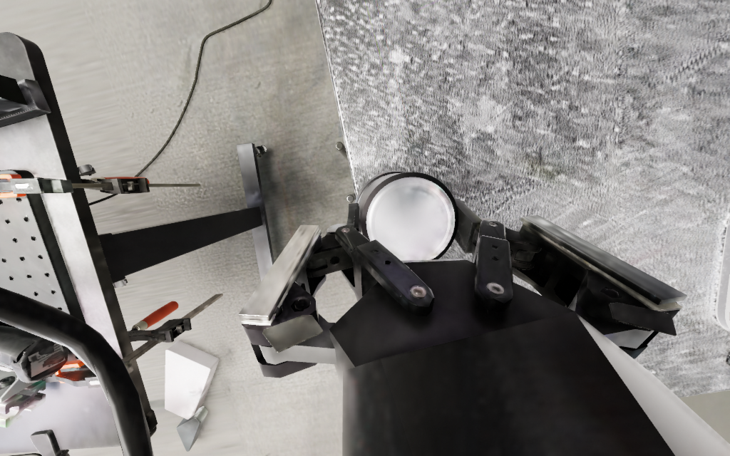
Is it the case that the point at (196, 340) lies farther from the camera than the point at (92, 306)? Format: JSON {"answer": true}
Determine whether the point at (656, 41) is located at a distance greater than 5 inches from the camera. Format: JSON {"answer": true}
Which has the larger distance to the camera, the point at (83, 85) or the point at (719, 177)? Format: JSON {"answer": "point at (83, 85)"}
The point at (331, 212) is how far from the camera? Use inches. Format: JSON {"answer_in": 43.0}
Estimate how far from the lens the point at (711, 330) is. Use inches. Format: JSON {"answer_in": 9.5}
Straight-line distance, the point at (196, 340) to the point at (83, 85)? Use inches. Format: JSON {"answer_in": 50.2}
